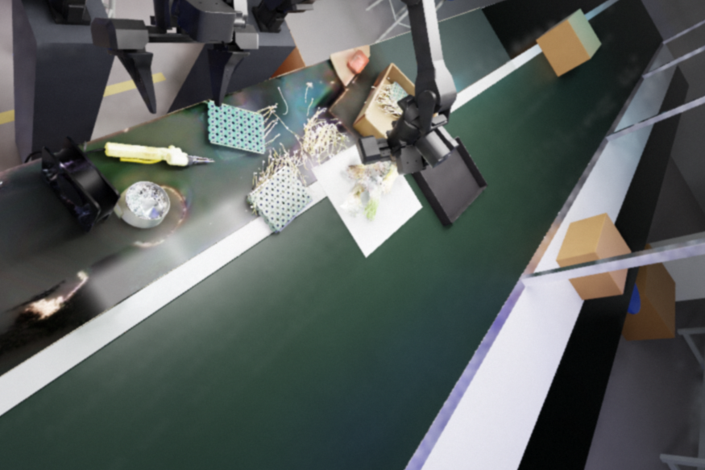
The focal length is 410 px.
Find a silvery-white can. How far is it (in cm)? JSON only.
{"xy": [137, 201], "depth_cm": 69.8}
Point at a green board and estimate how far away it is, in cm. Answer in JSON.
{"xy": [229, 118], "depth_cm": 86.9}
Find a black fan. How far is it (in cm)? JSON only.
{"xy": [80, 180], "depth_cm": 57.3}
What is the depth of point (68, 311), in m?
0.621
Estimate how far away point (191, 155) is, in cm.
81.4
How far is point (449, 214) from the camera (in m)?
1.226
